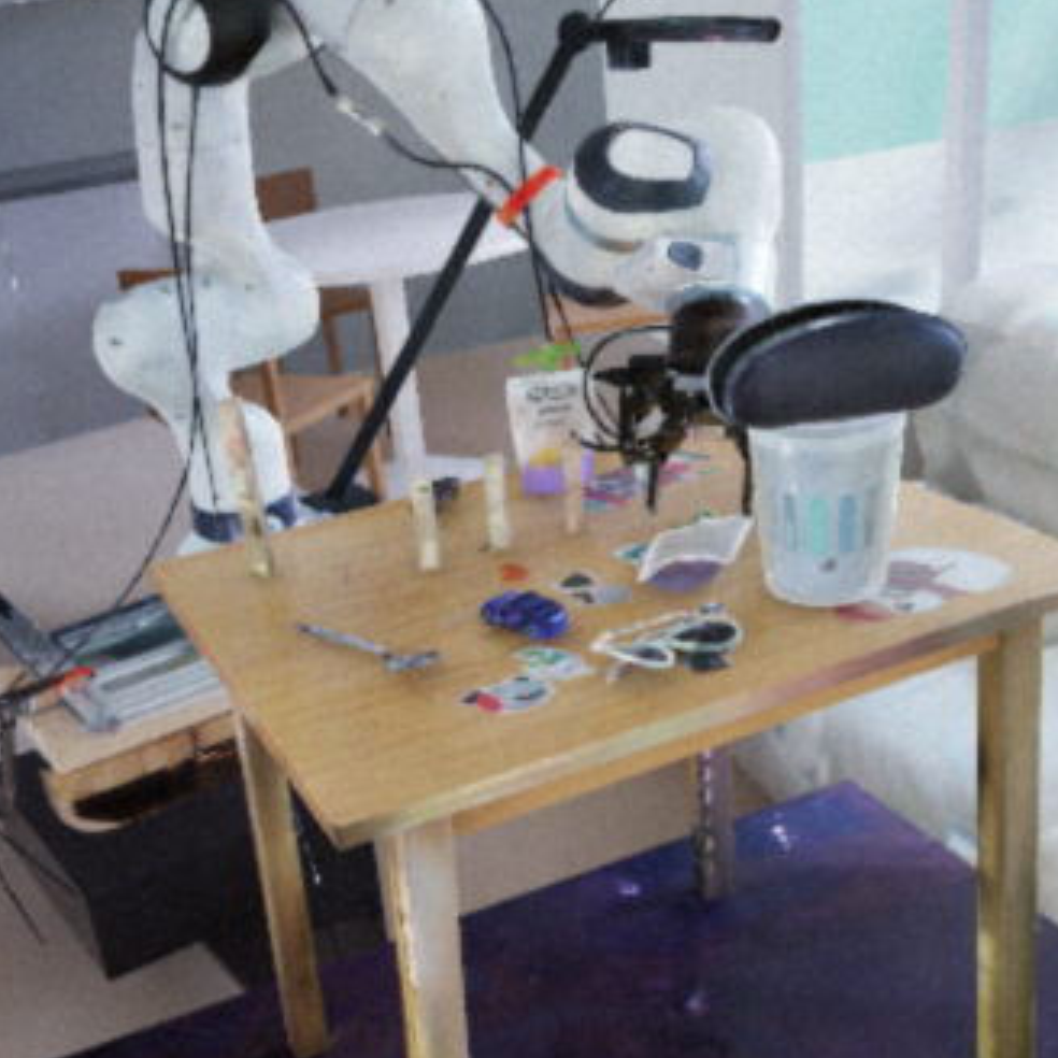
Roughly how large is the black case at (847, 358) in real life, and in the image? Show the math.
Real span ≈ 16.6 cm
Opposite edges: (707, 376), (967, 343)
Apparent span = √((967 - 707)² + (376 - 343)²) = 262 px
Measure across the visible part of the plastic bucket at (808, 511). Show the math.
Real span ≈ 9.4 cm
Opposite edges: (758, 521), (896, 505)
Apparent span = √((896 - 758)² + (521 - 505)²) = 139 px
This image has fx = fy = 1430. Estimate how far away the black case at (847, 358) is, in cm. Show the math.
Distance from the camera = focal length · real span / apparent span = 1430 · 16.6 / 262 = 90.6 cm
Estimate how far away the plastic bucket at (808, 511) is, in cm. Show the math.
Distance from the camera = focal length · real span / apparent span = 1430 · 9.4 / 139 = 96.7 cm
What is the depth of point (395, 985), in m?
1.548
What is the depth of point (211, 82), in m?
1.250
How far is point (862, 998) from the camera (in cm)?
143.9
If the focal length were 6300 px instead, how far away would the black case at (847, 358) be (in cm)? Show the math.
Distance from the camera = focal length · real span / apparent span = 6300 · 16.6 / 262 = 399.2 cm
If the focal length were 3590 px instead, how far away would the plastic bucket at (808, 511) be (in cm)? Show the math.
Distance from the camera = focal length · real span / apparent span = 3590 · 9.4 / 139 = 242.8 cm
